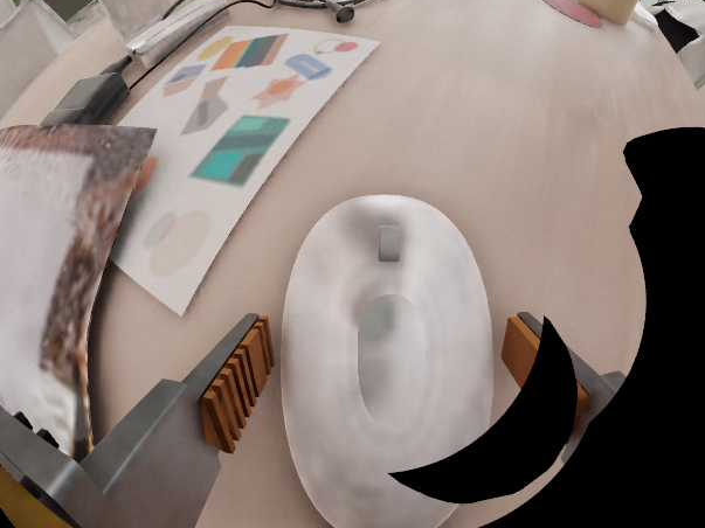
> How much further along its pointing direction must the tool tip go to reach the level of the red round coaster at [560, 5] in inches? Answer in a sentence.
The red round coaster is 9.8 in ahead.
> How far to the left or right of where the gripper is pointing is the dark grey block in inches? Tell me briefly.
8.6 in to the left, roughly.
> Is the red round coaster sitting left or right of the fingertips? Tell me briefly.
Right.
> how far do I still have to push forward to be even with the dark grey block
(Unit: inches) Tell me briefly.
3.8 in forward.
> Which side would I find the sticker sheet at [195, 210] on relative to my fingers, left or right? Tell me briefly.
left
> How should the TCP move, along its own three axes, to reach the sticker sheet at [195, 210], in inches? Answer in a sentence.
Go 3.5 in to the left, 1.2 in up and 2.3 in forward.
